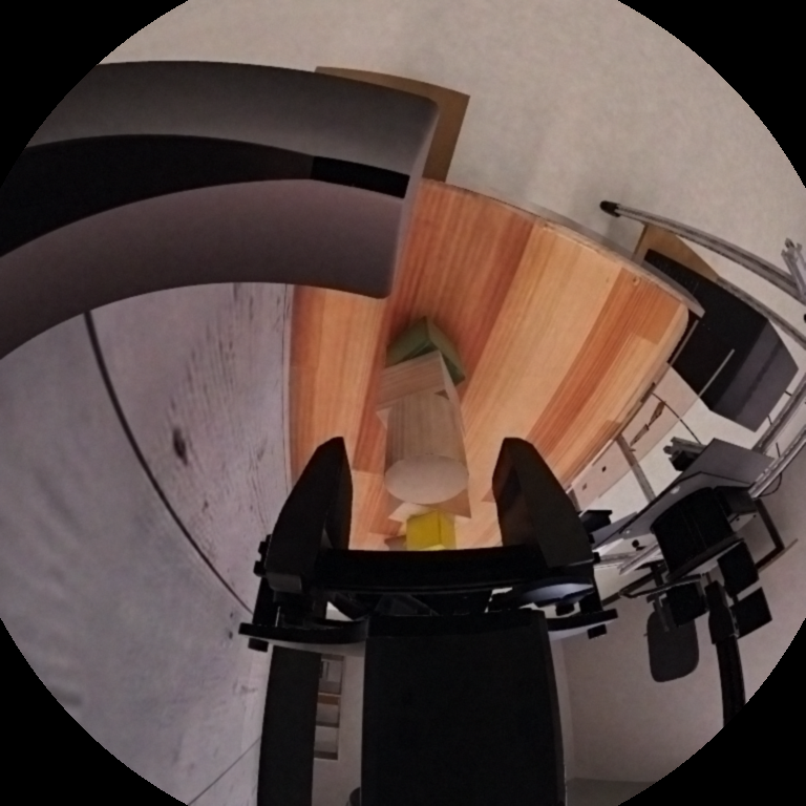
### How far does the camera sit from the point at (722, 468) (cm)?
19.9

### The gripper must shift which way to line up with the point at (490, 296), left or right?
right

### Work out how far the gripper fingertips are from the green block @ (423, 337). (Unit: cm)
5.9

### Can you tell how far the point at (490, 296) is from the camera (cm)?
15.1

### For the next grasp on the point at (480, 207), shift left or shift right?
right

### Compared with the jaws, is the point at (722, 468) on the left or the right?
right

